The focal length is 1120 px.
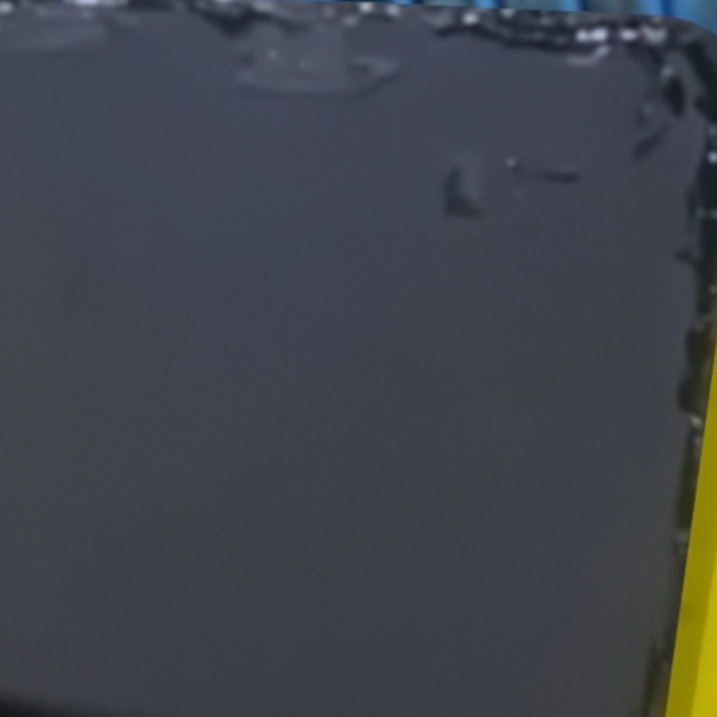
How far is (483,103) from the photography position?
9.2 cm

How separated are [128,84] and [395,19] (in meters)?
0.02

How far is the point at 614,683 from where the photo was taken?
10.9 cm

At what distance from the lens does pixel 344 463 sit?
10.2 cm

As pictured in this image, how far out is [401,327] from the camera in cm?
9.8

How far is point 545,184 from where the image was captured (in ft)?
0.31

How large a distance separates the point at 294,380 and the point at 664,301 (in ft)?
0.11

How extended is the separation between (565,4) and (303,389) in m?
0.04

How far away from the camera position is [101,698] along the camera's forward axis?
0.357 ft

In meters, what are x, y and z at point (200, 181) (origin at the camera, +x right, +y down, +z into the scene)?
(-0.013, -0.015, 0.094)

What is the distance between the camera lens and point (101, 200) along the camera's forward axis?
94 millimetres

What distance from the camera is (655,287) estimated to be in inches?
3.83

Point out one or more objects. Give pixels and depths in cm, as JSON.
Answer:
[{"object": "black back cover", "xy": [266, 435], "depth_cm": 10.1}]

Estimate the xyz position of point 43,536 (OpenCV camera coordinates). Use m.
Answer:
(-0.029, 0.016, 0.104)

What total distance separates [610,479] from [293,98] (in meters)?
0.04
